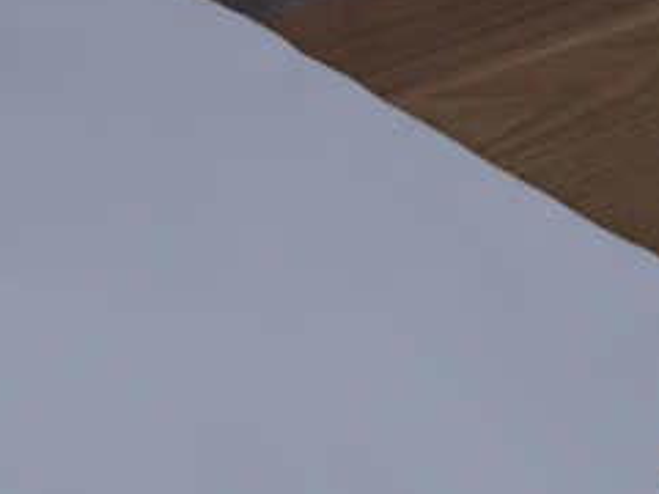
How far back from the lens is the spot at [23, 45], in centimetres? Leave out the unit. 47
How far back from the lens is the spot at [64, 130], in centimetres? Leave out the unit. 44
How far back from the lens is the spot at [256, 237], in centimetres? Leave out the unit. 40
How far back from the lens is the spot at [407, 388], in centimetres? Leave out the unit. 36
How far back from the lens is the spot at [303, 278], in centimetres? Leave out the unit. 39
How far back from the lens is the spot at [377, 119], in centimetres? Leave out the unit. 44
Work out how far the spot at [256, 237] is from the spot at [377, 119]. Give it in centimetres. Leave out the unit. 7
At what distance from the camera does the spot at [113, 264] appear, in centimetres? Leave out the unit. 39
